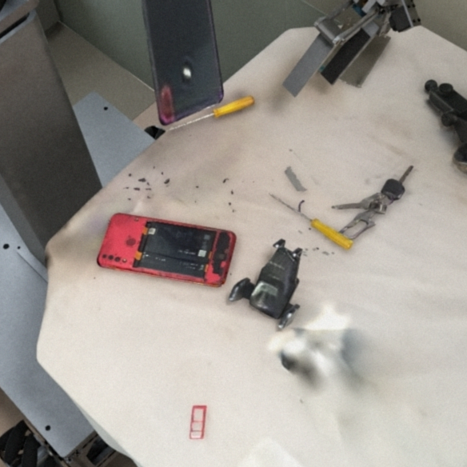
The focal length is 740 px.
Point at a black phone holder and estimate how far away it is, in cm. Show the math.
Position in the image: (269, 293)
Edges: (259, 311), (291, 251)
Apparent size = sqrt((291 - 259)**2 + (311 - 251)**2) = 68 px
Real size ~ 8.2 cm
Depth = focal length * real size / apparent size = 740 * 8.2 / 68 = 89.2 cm
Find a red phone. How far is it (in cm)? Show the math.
Position in the image: (172, 242)
Edges: (104, 239), (230, 260)
Apparent size = sqrt((230 - 104)**2 + (260 - 239)**2) = 128 px
Real size ~ 16.6 cm
Depth = focal length * real size / apparent size = 740 * 16.6 / 128 = 96.0 cm
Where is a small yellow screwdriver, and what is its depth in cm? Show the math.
Position in the image: (228, 108)
Edges: (169, 131), (254, 99)
Apparent size = sqrt((254 - 169)**2 + (131 - 99)**2) = 91 px
Real size ~ 12.3 cm
Depth = focal length * real size / apparent size = 740 * 12.3 / 91 = 100.0 cm
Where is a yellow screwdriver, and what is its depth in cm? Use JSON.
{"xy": [349, 244], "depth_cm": 88.8}
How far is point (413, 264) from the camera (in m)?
0.880
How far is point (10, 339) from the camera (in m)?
1.343
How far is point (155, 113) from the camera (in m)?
1.964
